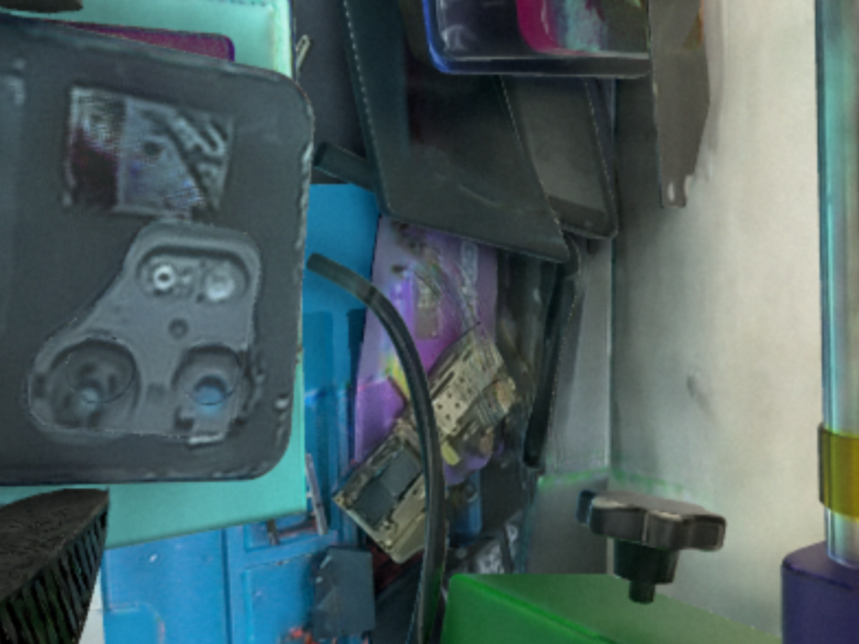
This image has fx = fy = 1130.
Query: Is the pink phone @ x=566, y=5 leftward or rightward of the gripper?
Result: right
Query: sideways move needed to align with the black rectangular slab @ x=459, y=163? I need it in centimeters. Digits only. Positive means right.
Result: 3
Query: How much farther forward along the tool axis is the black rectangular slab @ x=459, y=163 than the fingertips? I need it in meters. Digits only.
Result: 0.18
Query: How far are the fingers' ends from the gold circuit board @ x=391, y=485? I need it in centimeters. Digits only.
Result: 18
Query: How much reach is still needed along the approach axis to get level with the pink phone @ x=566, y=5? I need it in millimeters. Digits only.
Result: 143
